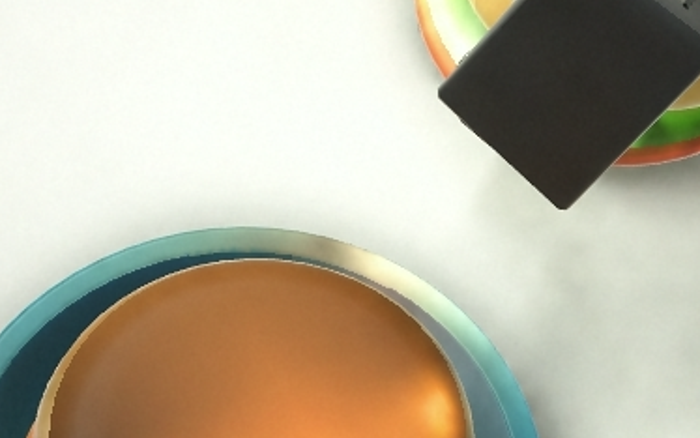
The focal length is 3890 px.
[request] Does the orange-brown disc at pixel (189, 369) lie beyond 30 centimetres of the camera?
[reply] yes
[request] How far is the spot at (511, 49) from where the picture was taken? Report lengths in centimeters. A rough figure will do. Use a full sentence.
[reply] The spot at (511, 49) sits 58 centimetres from the camera.
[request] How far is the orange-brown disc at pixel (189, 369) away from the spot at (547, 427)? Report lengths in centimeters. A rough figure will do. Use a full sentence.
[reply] Measured in 3D, the distance from the orange-brown disc at pixel (189, 369) to the spot at (547, 427) is 8 centimetres.
